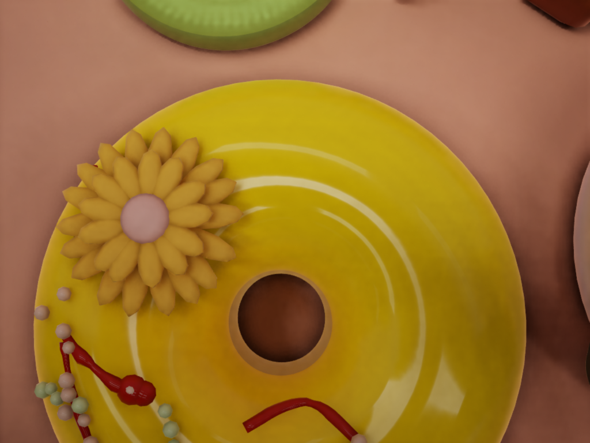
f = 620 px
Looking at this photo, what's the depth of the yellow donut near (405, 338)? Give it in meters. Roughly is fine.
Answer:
0.07 m.
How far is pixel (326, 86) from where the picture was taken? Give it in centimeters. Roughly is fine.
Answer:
8 cm.
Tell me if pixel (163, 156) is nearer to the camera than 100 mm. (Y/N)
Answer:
Y.
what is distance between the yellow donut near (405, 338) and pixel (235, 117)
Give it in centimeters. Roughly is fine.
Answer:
3 cm.
